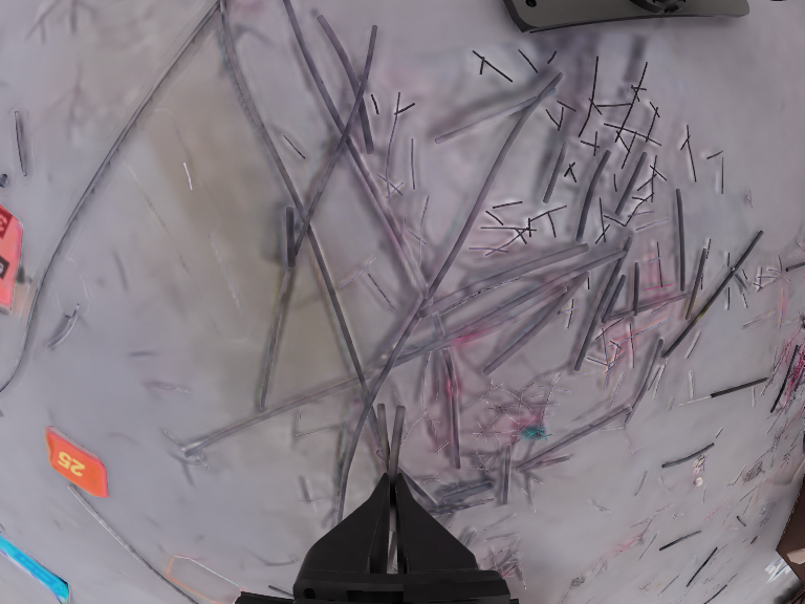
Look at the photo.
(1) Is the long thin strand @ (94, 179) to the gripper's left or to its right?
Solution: left
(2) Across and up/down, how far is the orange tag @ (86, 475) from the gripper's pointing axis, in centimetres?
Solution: left by 26.3, then down by 6.0
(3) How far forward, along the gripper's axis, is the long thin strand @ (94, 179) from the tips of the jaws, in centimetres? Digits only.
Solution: 0.6
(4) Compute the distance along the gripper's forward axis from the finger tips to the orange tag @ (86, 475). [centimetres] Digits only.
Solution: 6.8
